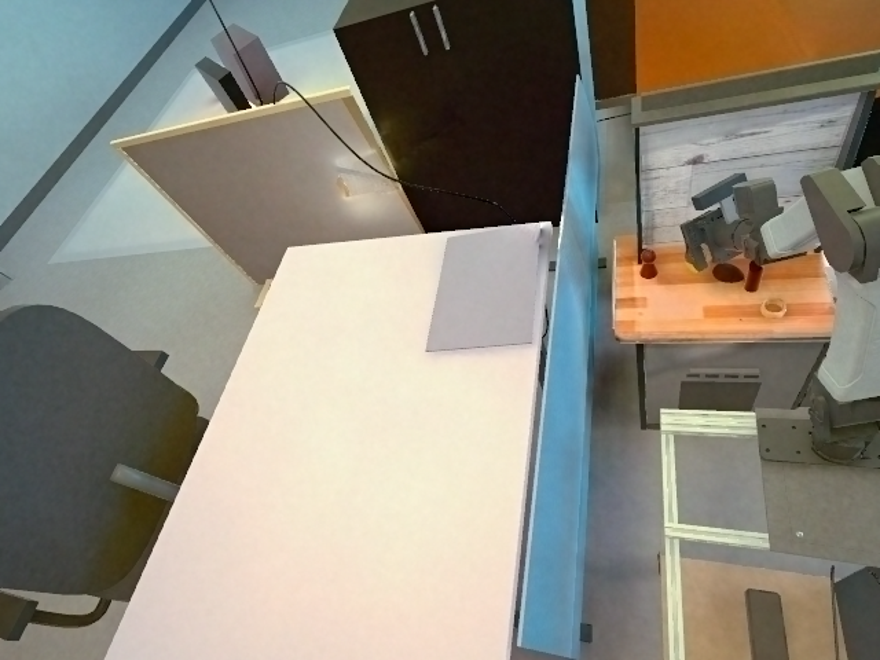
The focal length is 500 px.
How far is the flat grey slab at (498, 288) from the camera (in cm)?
108.2
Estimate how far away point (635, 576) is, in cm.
128.4
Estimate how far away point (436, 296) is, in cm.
105.8
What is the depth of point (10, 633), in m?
0.98
